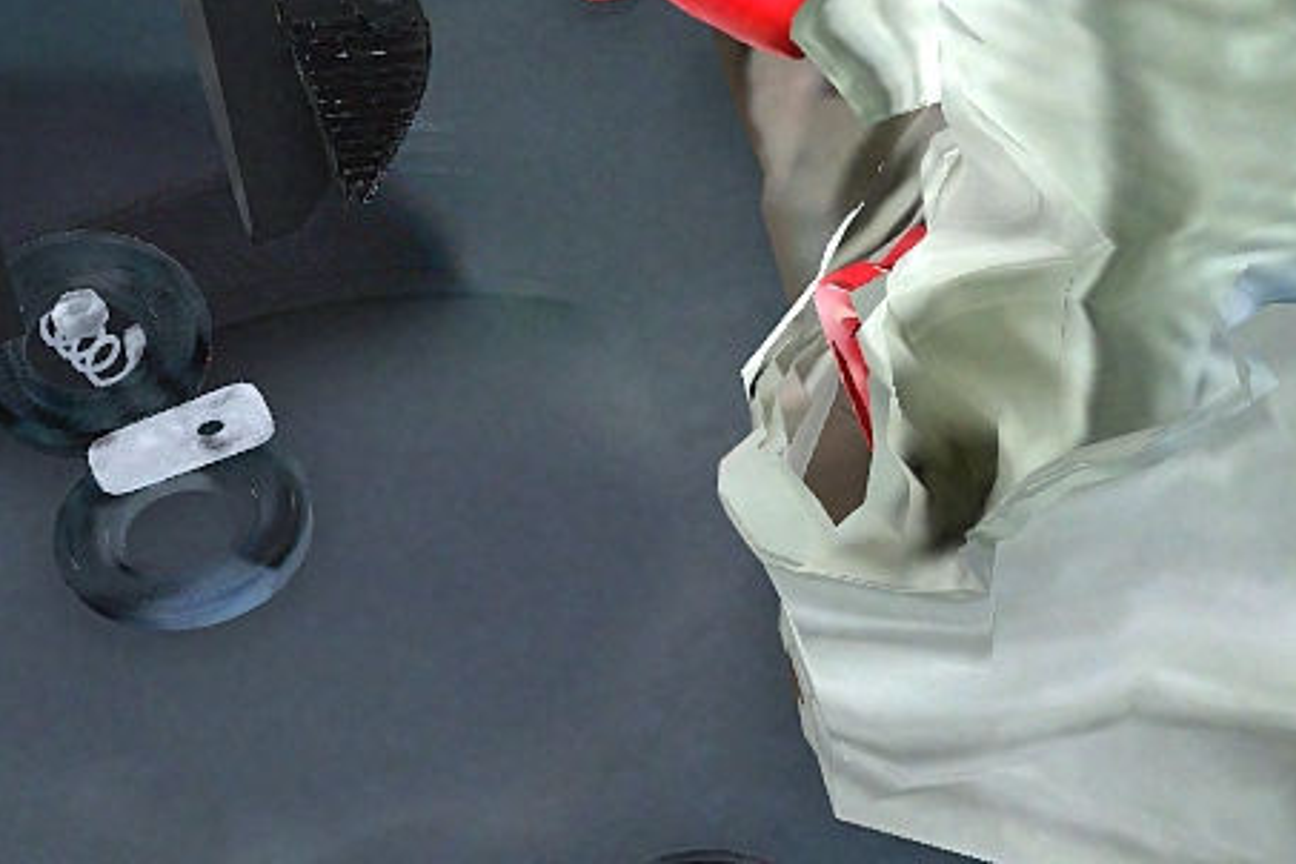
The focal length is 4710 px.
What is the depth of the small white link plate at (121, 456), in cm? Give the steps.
Actual size ≈ 3.4 cm
Opposite edges: (94, 474), (265, 406)
Apparent size = sqrt((265 - 94)^2 + (474 - 406)^2) = 184 px
Distance from the camera = focal length * actual size / apparent size = 4710 * 3.4 / 184 = 87.0 cm
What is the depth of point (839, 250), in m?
0.86
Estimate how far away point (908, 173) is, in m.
0.88
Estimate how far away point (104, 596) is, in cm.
84.5
